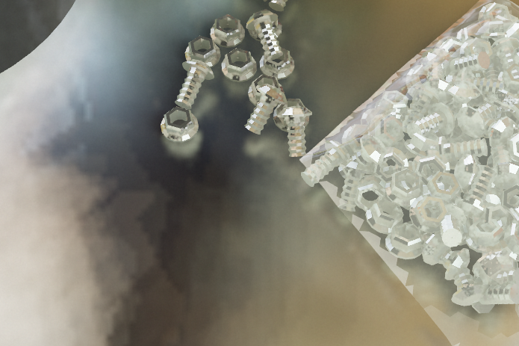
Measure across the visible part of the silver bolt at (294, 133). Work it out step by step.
Physical size ~ 1.5 cm
Edge pixels: (294, 106), (294, 156)
Size in the image = 156 - 106 = 50 px
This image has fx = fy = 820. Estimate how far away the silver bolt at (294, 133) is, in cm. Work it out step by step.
Distance from the camera = focal length * physical size / size in the image = 820 * 1.5 / 50 = 24.6 cm
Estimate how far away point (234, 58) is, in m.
0.264
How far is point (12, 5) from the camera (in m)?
0.101
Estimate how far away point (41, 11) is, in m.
0.108
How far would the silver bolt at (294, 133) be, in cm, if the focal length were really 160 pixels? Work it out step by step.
Distance from the camera = focal length * physical size / size in the image = 160 * 1.5 / 50 = 4.8 cm
